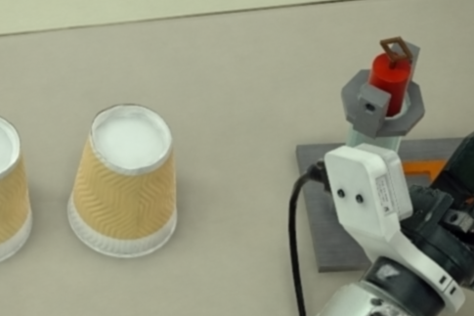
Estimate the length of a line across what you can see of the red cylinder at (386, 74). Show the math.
Physical size ≈ 2.4 cm
Edges: (370, 71), (408, 80)
Size in pixels = √((408 − 370)² + (80 − 71)²) = 39 px
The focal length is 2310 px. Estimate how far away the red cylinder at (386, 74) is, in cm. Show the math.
Depth = focal length × physical size ÷ size in pixels = 2310 × 2.4 ÷ 39 = 142.2 cm
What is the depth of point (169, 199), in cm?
149.0
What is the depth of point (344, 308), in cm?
135.4
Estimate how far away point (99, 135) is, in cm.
146.7
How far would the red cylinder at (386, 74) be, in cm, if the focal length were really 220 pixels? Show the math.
Depth = focal length × physical size ÷ size in pixels = 220 × 2.4 ÷ 39 = 13.5 cm
